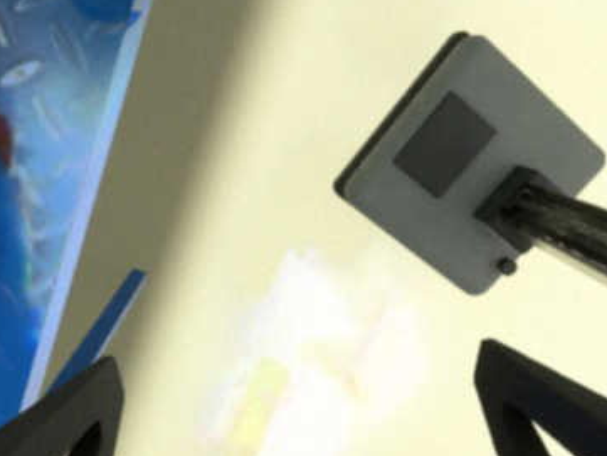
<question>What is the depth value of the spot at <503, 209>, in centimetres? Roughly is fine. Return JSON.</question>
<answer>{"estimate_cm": 103}</answer>
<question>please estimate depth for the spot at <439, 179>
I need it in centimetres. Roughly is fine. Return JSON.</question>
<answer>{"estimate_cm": 109}</answer>
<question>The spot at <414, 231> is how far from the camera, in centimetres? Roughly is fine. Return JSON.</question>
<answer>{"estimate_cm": 113}</answer>
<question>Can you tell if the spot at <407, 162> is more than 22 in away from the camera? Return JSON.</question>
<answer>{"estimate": true}</answer>
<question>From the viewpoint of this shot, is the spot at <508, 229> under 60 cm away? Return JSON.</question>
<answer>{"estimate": false}</answer>
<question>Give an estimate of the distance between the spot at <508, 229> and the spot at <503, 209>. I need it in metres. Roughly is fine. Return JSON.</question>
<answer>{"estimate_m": 0.05}</answer>
